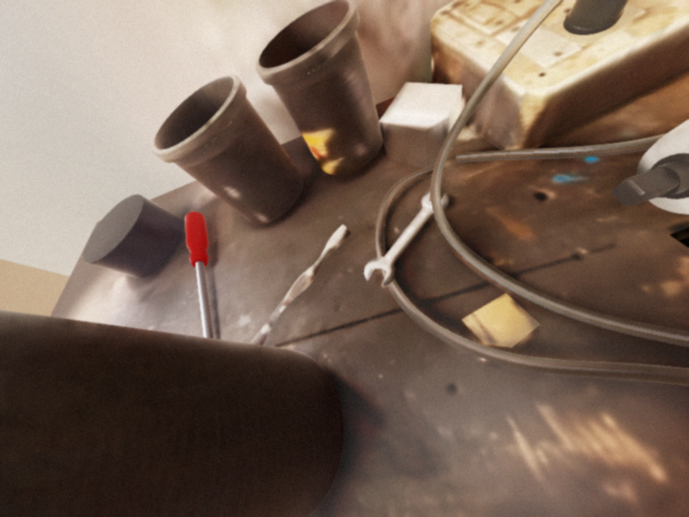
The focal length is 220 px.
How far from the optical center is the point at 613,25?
15.1cm

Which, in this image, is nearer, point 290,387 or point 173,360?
point 173,360

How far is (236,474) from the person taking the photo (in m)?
0.08

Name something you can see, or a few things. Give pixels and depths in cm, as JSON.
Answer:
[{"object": "short dark cylinder", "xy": [132, 241], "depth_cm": 29.8}, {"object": "small tan square", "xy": [509, 319], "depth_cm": 14.7}, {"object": "sleeve", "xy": [215, 144], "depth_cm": 19.8}, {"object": "grey cord", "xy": [608, 321], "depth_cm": 12.6}]

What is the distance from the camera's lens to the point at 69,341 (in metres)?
0.06

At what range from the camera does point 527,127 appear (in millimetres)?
179

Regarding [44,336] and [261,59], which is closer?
[44,336]

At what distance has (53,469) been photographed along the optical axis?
45 millimetres

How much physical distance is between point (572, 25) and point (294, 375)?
0.31 m

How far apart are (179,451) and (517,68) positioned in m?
0.28

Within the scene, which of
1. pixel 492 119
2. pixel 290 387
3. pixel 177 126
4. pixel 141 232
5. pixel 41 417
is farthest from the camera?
pixel 141 232

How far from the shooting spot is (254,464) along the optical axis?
0.09m

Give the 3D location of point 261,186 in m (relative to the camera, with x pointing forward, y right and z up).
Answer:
(0.245, -0.092, 0.080)

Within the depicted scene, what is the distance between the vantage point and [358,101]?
0.21 meters

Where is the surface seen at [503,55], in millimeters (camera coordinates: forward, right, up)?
(156, 112, 143)

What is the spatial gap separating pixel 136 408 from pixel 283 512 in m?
0.09

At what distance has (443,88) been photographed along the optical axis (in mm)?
207

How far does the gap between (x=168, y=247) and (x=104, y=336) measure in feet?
1.06
